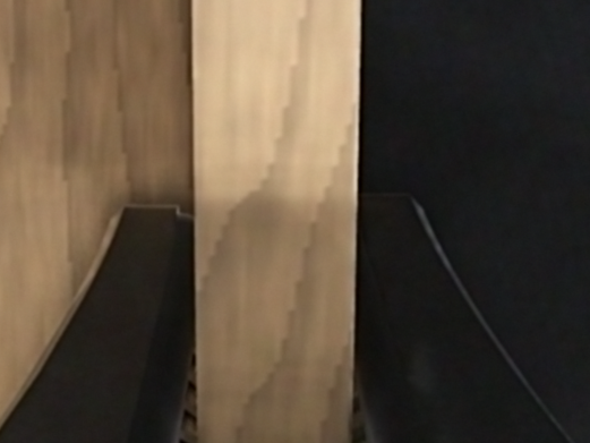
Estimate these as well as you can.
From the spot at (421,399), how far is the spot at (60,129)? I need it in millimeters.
42 mm.
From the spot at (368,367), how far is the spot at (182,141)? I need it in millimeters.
34 mm.
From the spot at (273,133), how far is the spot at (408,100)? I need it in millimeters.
44 mm.
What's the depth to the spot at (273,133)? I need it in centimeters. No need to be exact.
7 cm.
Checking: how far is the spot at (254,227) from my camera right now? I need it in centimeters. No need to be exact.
7 cm.
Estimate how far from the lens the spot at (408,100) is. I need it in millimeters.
115 mm.
